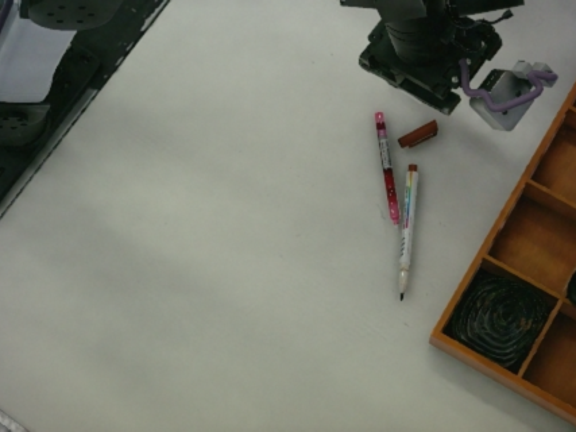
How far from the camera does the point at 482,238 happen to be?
1.31 m

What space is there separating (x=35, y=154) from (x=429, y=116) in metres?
0.40

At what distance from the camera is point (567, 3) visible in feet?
4.49

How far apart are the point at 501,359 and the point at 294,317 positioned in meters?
0.20

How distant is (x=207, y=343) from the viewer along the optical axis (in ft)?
4.28

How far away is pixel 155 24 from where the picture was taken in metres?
1.39

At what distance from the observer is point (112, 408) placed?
1295 millimetres

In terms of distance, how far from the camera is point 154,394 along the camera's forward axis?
129.6 centimetres

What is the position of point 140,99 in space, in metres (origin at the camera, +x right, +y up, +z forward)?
(-0.150, 0.119, 1.374)

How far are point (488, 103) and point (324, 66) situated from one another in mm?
274

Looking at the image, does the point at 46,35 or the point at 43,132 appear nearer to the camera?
the point at 46,35

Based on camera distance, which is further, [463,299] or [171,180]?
[171,180]

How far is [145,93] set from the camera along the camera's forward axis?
1.38m

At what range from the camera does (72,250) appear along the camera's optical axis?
1.34 meters

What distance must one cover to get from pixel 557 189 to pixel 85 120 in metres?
0.48

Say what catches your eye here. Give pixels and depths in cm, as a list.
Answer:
- red pen (385,157): 133.0 cm
- white pen (413,173): 132.3 cm
- brown pen cap (410,137): 133.2 cm
- dark green rolled cloth (526,326): 121.3 cm

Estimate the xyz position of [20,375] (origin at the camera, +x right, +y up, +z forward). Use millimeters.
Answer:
(-259, -155, 1309)

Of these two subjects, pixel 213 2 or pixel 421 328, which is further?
pixel 213 2
